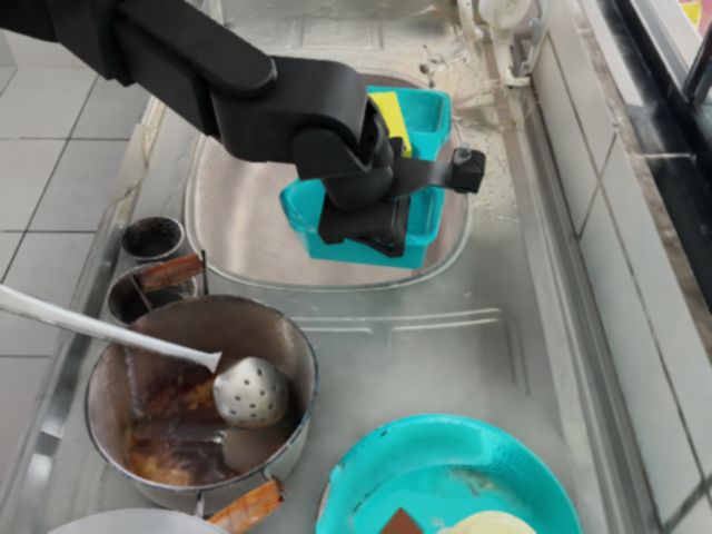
Query: What's nearer the camera in this picture, the small dark round cup at [148, 234] or the metal skimmer at [245, 384]?
Result: The metal skimmer.
Query: What's nearer the camera in this picture, the spot at [616, 8] or the white tap at [471, 42]?
Result: The spot at [616, 8].
Query: What's nearer the camera in this picture, the spot at [385, 388] or the spot at [474, 92]?
Result: The spot at [385, 388].
Query: What's nearer the camera in this picture, the spot at [178, 482] or the spot at [274, 19]?
Result: The spot at [178, 482].
Query: Would you say the spot at [128, 339] sits under 100 cm away from the camera? (Y/N)
Result: Y.
Query: How far away from the viewer does the spot at [350, 149] sit?
Result: Around 50.9 cm.
